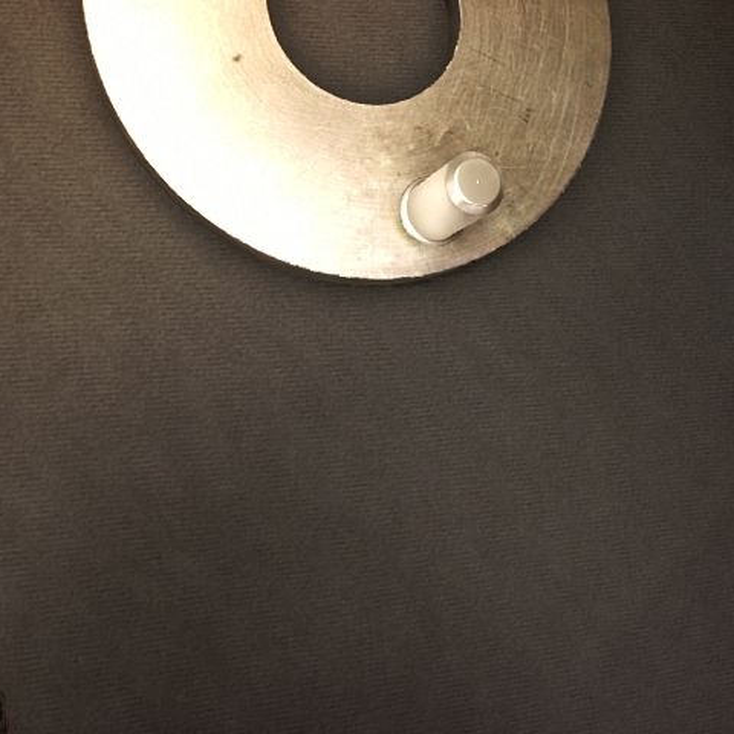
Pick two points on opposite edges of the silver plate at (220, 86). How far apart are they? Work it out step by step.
Real span ≈ 12.0 cm
Opposite edges: (125, 142), (592, 142)
Span in pixels = 592 - 125 = 467 px
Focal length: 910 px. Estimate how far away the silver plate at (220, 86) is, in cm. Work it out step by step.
Depth = focal length · real span / span in pixels = 910 · 12.0 / 467 = 23.4 cm
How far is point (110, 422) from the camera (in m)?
0.208
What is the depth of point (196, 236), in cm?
21.7
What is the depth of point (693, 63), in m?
0.257
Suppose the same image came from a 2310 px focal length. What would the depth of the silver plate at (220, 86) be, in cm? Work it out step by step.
Depth = focal length · real span / span in pixels = 2310 · 12.0 / 467 = 59.4 cm
